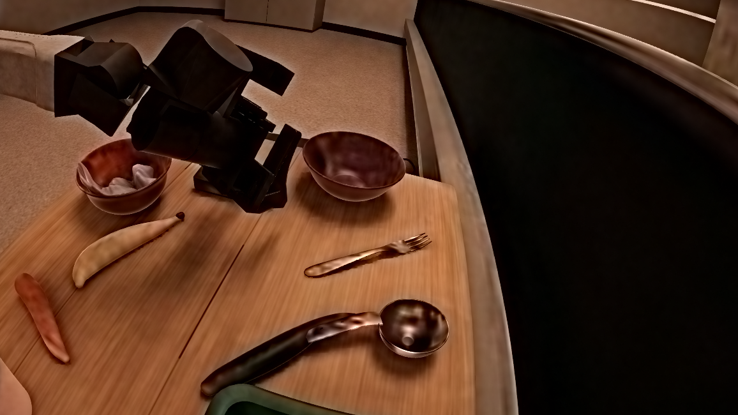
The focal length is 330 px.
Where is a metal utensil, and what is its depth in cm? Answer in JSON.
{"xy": [396, 247], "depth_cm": 43.6}
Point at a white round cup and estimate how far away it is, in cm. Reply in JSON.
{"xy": [10, 381], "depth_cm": 15.1}
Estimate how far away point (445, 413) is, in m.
0.257
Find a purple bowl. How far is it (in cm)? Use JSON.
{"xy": [361, 159], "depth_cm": 57.2}
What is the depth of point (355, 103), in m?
2.054
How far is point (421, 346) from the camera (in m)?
0.312
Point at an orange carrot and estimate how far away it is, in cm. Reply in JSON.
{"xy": [41, 303], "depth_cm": 24.4}
